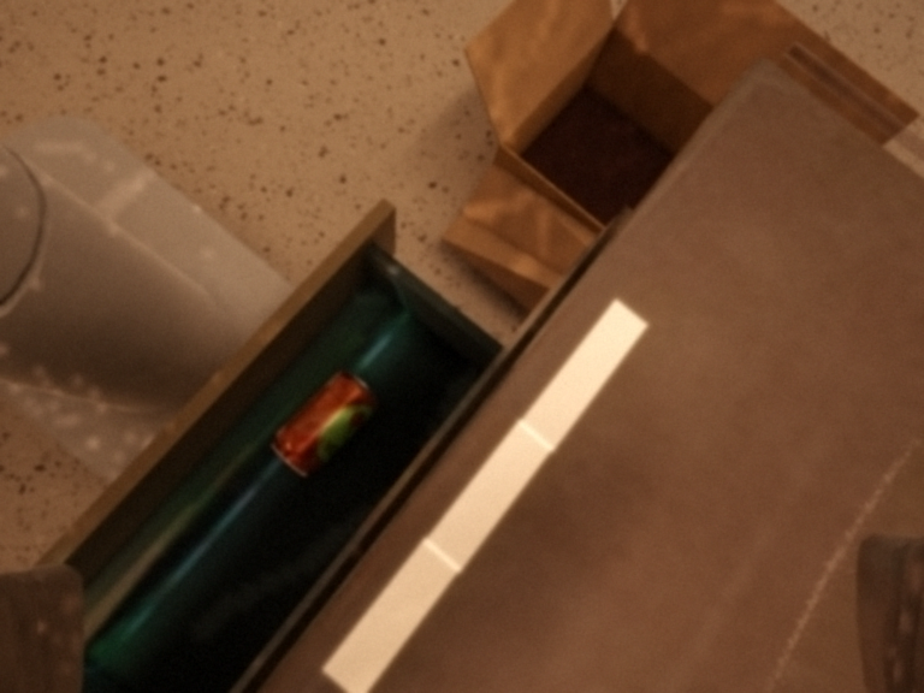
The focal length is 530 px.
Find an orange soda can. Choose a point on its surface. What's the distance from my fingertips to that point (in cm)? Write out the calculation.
Where the fingertips would meet: pixel (476, 589), depth ≈ 8.9 cm
Orange soda can: pixel (343, 413), depth ≈ 60.0 cm
Forward = object depth − fingertip depth = 60.0 − 8.9 = 51.1 cm
Right of the fingertips ≈ -13.8 cm
Down from the fingertips ≈ 3.5 cm
Distance = √(forward² + right² + down²) = √(51.1² + (-13.8)² + 3.5²) = 53.0 cm
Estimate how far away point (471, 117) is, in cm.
116.3
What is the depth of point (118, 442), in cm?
67.6
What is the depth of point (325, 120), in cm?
111.7
